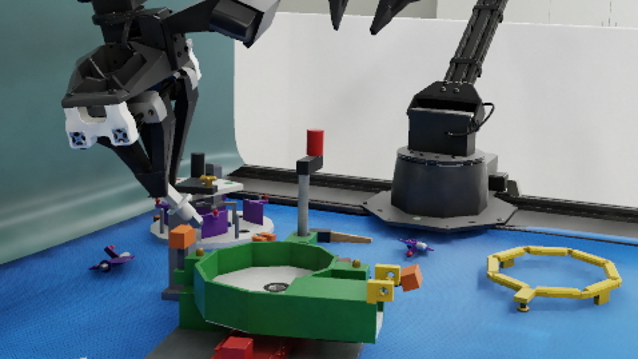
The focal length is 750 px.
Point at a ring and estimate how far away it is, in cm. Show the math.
Location: (605, 287)
Opposite edges: (494, 282), (616, 270)
Span in the image = √((616 - 494)² + (282 - 270)²) = 123 px
Physical span ≈ 13.6 cm
Distance from the camera = focal length · physical span / span in the image = 750 · 13.6 / 123 = 82.9 cm
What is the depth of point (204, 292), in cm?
60.1
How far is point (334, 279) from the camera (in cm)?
61.5
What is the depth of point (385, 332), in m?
0.674
